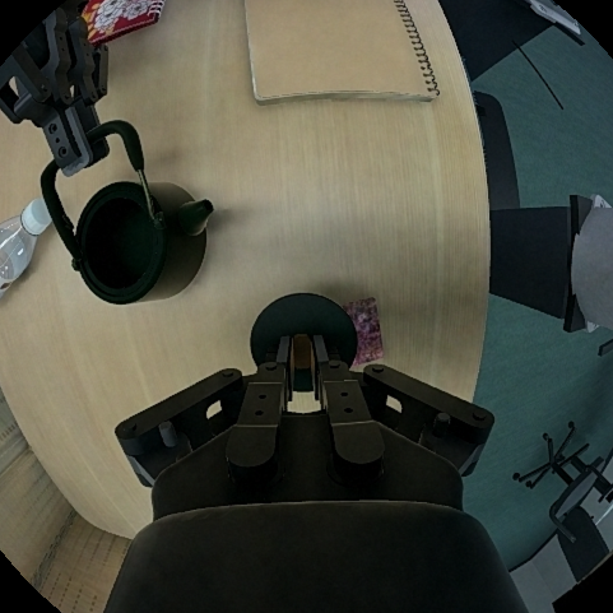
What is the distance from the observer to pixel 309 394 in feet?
0.759

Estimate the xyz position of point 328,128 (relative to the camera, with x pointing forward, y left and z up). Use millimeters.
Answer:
(178, -16, 139)

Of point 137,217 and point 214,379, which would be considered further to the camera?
point 137,217

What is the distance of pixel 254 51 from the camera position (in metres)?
0.146

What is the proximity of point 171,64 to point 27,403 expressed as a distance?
0.472m

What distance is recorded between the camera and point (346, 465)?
0.177 ft

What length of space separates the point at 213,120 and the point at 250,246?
0.111 metres

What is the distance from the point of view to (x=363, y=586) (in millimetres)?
15

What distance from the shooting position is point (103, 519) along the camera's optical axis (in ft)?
0.966

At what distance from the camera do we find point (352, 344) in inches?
6.31

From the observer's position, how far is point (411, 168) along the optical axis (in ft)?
0.617

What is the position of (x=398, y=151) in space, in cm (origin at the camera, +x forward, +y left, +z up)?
(18.4, -7.3, 12.5)

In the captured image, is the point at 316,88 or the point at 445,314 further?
the point at 445,314

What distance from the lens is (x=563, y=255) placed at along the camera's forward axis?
0.218 meters

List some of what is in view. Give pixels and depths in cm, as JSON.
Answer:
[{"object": "brown spiral notebook", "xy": [379, 49], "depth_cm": 14.8}, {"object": "black container", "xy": [117, 245], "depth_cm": 18.7}, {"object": "clear plastic bottle", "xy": [14, 244], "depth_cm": 13.9}]

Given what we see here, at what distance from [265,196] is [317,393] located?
0.473 feet

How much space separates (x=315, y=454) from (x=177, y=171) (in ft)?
0.704

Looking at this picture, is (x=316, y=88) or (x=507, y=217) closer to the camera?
(x=316, y=88)
